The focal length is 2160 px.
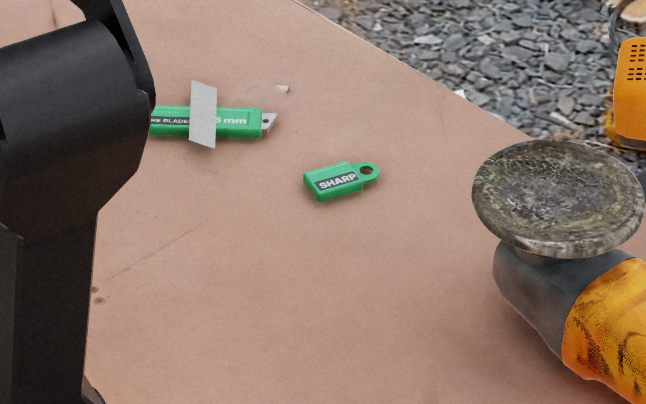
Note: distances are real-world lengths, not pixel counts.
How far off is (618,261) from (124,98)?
492mm

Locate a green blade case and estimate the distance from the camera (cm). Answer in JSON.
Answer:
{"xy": [227, 120], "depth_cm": 148.6}

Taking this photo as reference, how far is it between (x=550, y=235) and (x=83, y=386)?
324 millimetres

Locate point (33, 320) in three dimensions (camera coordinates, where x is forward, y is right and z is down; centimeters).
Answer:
(97.2, -13.0, 5.3)

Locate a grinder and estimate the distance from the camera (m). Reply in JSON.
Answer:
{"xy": [578, 217], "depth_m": 1.266}

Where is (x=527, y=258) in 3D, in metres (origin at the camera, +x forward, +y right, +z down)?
(1.298, 0.123, 0.034)

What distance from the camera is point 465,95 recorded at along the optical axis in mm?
2425

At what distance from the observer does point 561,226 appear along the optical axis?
126.0 centimetres

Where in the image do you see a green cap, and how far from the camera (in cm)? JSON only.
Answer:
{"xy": [333, 184], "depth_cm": 143.4}

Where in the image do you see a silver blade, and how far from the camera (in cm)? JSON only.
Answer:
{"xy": [204, 111], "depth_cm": 149.0}

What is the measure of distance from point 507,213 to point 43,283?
39.1 centimetres

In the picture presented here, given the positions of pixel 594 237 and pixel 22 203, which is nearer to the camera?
pixel 22 203

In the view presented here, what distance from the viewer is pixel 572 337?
4.183ft

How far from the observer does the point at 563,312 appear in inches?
50.22

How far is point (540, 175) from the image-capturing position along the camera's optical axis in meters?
1.294

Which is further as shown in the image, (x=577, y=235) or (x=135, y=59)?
(x=577, y=235)

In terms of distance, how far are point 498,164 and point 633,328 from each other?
0.430 feet

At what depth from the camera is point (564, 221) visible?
126.3cm

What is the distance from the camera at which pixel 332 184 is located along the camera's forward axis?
4.705ft

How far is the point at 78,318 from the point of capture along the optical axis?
0.991 meters

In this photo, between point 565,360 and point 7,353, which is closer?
point 7,353
